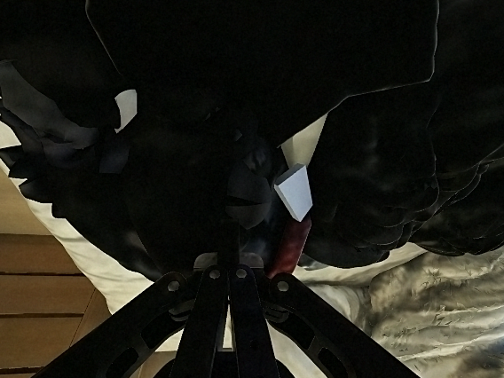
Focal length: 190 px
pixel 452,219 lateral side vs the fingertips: right
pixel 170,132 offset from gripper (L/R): left: 4.1 centimeters
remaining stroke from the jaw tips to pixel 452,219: 15.6 centimeters
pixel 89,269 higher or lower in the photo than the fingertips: lower
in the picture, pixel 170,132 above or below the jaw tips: above
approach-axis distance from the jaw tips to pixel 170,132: 3.6 centimeters
